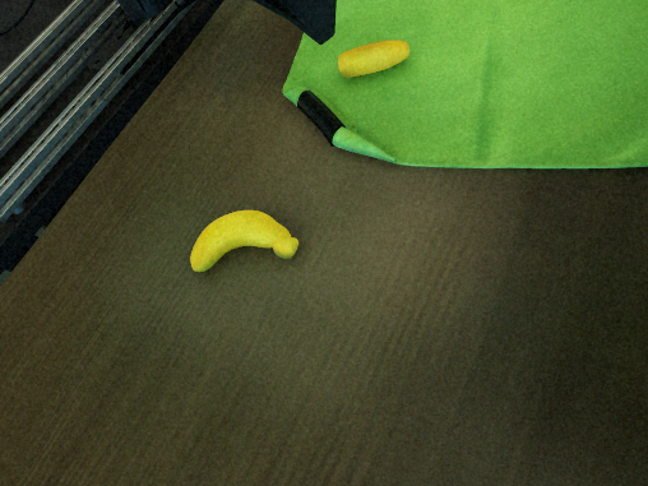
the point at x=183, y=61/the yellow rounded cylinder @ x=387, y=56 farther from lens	The point at x=183, y=61.
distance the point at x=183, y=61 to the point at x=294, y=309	28cm.
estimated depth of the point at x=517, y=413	20cm.
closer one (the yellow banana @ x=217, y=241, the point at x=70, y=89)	The yellow banana @ x=217, y=241.
